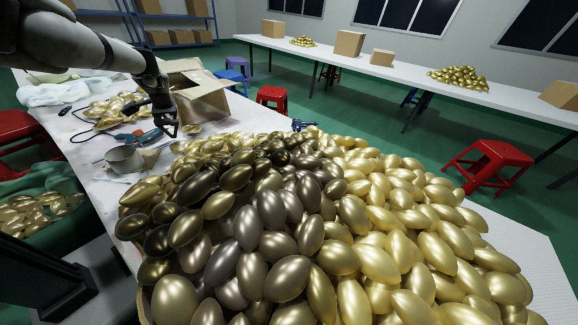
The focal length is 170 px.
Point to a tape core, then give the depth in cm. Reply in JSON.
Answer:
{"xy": [126, 153], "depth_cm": 62.1}

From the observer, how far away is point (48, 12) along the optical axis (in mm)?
222

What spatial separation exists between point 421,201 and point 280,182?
1.448 feet

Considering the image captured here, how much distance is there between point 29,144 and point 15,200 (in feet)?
2.996

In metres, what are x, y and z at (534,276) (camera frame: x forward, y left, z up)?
(0.473, -0.673, -0.313)

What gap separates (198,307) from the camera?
0.246 metres

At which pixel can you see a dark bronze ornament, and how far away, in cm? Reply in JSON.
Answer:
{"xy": [198, 184], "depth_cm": 30.1}

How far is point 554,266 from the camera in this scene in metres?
0.502

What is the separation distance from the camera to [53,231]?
80.1cm

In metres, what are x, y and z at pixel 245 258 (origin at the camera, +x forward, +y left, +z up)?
(0.285, 0.071, -0.159)

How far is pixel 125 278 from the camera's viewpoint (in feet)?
2.604

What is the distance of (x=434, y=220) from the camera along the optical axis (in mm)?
408

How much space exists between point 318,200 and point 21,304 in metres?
1.046

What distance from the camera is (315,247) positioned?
29.7 cm

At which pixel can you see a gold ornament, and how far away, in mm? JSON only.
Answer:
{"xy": [213, 146], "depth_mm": 528}

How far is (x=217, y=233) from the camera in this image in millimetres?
366

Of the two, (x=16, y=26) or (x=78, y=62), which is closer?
(x=16, y=26)

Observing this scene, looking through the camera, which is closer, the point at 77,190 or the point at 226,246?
the point at 226,246

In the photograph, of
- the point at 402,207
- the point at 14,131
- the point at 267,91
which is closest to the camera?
the point at 402,207

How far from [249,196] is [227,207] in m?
0.108
